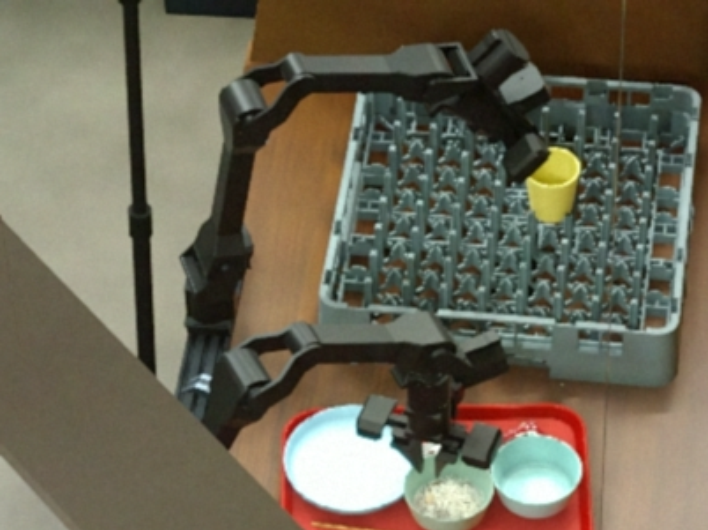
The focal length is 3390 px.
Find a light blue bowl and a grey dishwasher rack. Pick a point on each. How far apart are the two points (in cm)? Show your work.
Light blue bowl: at (523, 481), depth: about 454.1 cm
Grey dishwasher rack: at (671, 103), depth: about 492.2 cm
Offset in the image plane: about 58.9 cm
Depth offset = 492.2 - 454.1 = 38.1 cm
Straight-line distance = sqrt(offset in the image plane^2 + depth offset^2) = sqrt(58.9^2 + 38.1^2) = 70.1 cm
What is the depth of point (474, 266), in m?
4.812
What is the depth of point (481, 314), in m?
4.610
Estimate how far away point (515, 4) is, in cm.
497.0
